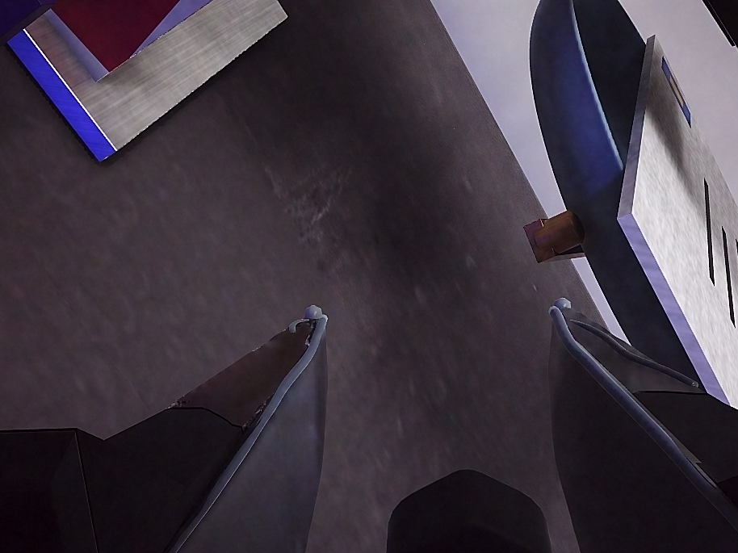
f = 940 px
- lateral correction for the white envelope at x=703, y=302: Right by 7.9 cm.
- end effector to the white envelope axial: 12.4 cm.
- the light-brown wooden hook at x=546, y=235 sideways distance from gripper: Right by 3.6 cm.
- point x=366, y=134 horizontal offset from tool tip: Left by 2.7 cm.
- fingertips to point x=161, y=10: Left by 7.7 cm, up by 1.9 cm, forward by 17.0 cm.
